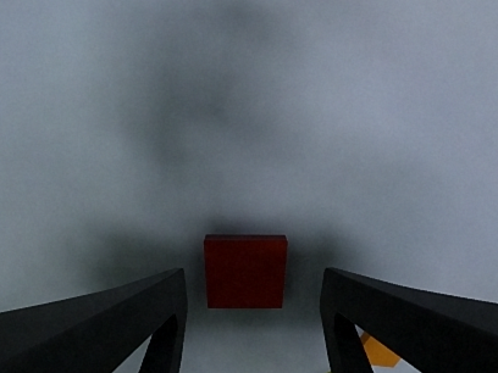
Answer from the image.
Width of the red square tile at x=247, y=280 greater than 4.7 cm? no
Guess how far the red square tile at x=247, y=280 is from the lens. 9.3 cm
